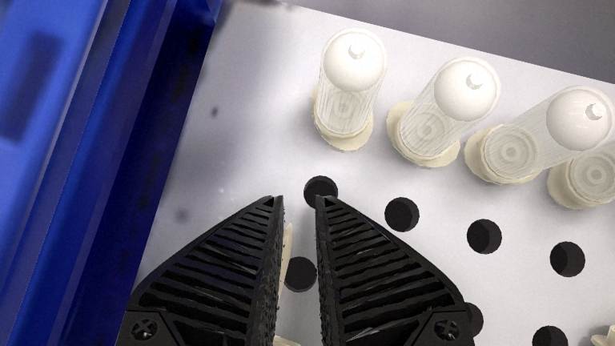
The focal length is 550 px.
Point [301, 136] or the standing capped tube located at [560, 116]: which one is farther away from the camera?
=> point [301, 136]
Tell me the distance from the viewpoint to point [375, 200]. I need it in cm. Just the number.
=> 16.2
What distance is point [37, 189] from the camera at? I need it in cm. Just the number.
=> 10.9
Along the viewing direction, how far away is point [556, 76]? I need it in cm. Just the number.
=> 16.7
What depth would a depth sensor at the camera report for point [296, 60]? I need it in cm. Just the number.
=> 16.8
